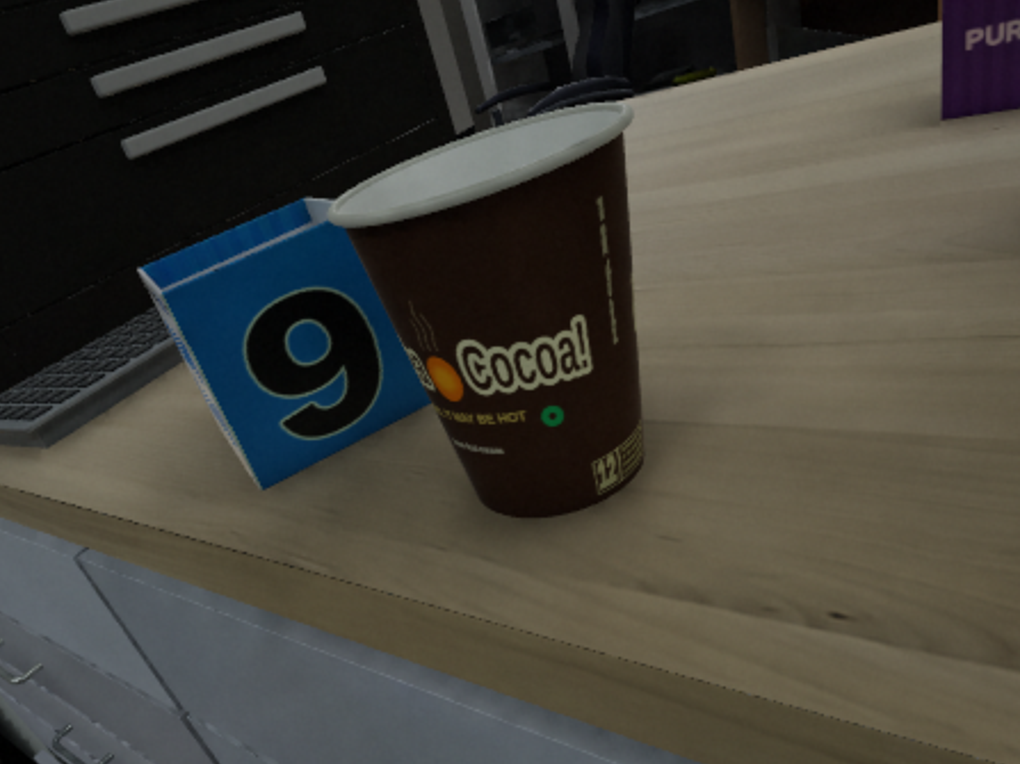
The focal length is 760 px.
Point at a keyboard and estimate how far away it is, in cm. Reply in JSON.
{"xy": [60, 402], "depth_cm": 48.5}
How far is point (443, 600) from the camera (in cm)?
23.0
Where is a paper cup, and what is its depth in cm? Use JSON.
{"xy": [475, 272], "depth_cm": 19.8}
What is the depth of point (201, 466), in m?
0.38
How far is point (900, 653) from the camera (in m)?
0.17
